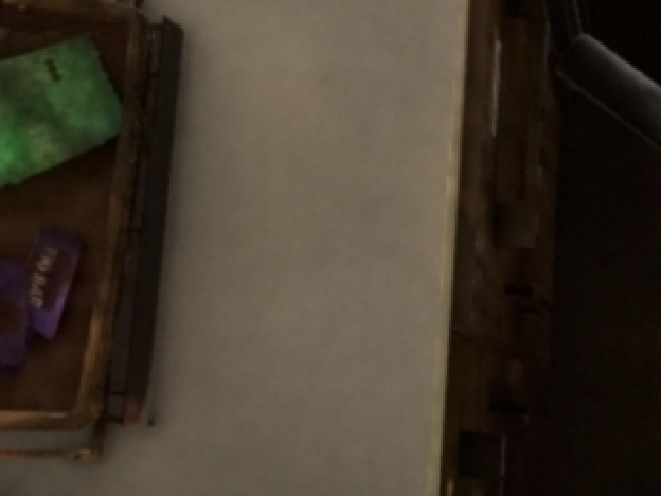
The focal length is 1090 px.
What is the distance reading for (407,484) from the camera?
70.6 centimetres

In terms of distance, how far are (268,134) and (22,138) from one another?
174 mm

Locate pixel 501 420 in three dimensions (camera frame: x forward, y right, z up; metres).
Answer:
(1.020, 0.161, -0.162)

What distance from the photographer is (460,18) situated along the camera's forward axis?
29.50 inches

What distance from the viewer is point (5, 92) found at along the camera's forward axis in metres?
0.794

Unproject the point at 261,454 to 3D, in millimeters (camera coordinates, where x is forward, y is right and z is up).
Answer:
(737, -46, -139)

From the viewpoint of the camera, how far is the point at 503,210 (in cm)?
83.0

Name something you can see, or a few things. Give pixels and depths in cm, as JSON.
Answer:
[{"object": "dark cabinet", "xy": [488, 121], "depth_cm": 79.5}]

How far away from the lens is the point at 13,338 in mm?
759

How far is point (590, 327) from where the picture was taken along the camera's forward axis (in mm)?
1528

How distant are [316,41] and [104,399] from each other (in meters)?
0.291

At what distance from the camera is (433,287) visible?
0.721 m

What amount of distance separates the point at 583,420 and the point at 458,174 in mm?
846

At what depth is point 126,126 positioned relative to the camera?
75.6cm
